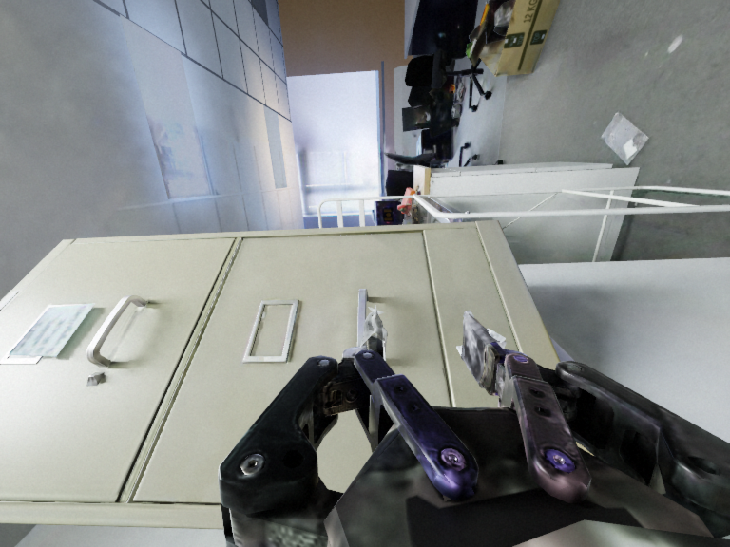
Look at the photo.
### The spot at pixel (385, 246) closer than 40 inches to the lens?
(A) Yes (B) No
(A)

### distance from camera to the clear bag at (626, 150)?
(A) 73.2 inches (B) 48.1 inches
(B)

### The spot at pixel (360, 510) or the spot at pixel (676, 340), which one's closer?
(A) the spot at pixel (676, 340) (B) the spot at pixel (360, 510)
(B)

### Please verify whether the lens is less than 10 inches from the paper note at (51, 322).
(A) Yes (B) No
(B)

### Could you estimate how far the spot at pixel (383, 235) is from the camera?
(A) 18.0 inches (B) 37.8 inches
(A)

### Ranking the spot at pixel (125, 278) and the spot at pixel (426, 382) by distance from the camera, which comes out farther?
(A) the spot at pixel (426, 382) (B) the spot at pixel (125, 278)
(B)

### Range to the spot at pixel (155, 439)?
(A) 11.3 inches (B) 5.2 inches
(A)

